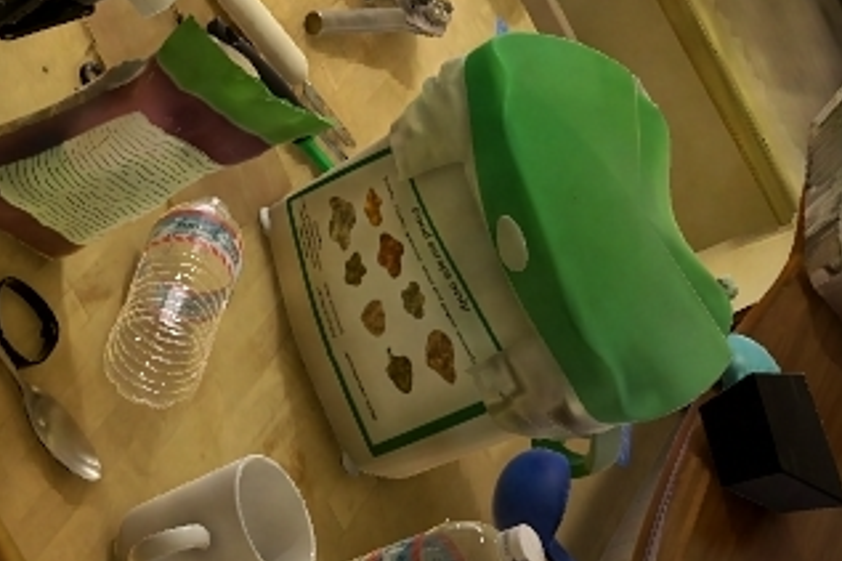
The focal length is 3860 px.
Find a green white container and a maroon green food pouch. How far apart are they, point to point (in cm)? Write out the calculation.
Green white container: at (532, 160), depth ≈ 247.7 cm
Maroon green food pouch: at (33, 171), depth ≈ 228.8 cm
Difference in the image plane ≈ 31.5 cm
Depth difference = 247.7 - 228.8 = 18.9 cm
Total distance = √(difference in the image plane² + depth difference²) = √(31.5² + 18.9²) = 36.7 cm
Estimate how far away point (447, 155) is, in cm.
251.2
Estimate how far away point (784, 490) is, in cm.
269.9
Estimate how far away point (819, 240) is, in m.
2.985
